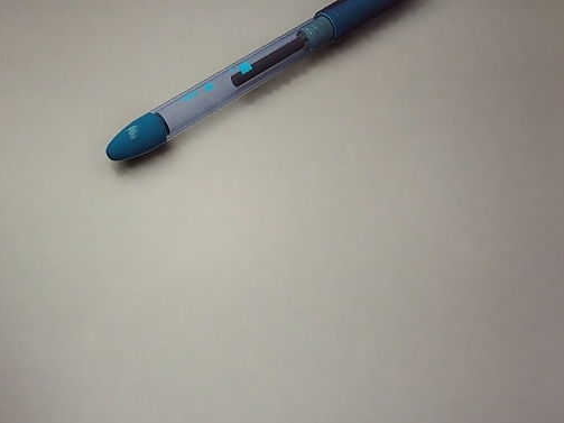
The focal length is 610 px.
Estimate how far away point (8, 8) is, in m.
0.270
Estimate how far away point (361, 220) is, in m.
0.159
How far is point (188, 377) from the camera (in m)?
0.137
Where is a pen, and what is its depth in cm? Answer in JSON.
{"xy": [146, 140], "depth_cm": 18.2}
